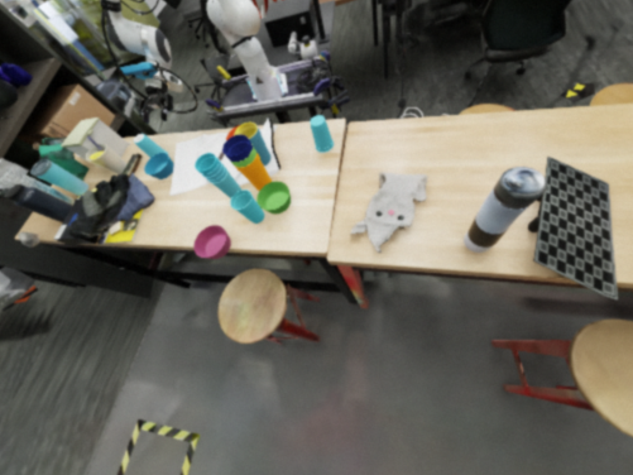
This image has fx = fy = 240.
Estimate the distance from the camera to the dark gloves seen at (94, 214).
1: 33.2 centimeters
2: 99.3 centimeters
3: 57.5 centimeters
2: 99.3 centimeters
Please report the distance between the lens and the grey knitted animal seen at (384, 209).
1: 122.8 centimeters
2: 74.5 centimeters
2: 74.5 centimeters
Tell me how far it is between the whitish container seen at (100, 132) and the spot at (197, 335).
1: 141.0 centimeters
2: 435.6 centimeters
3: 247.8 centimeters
1: 141.0 centimeters
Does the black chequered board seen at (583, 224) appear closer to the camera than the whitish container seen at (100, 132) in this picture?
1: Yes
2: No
1: Yes
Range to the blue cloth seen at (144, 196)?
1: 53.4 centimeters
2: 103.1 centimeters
2: 103.1 centimeters
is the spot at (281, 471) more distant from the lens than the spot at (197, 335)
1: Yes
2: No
2: No
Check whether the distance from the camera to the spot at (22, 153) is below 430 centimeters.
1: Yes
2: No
1: Yes
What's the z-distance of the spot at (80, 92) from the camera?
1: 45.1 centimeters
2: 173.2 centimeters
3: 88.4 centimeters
2: 173.2 centimeters
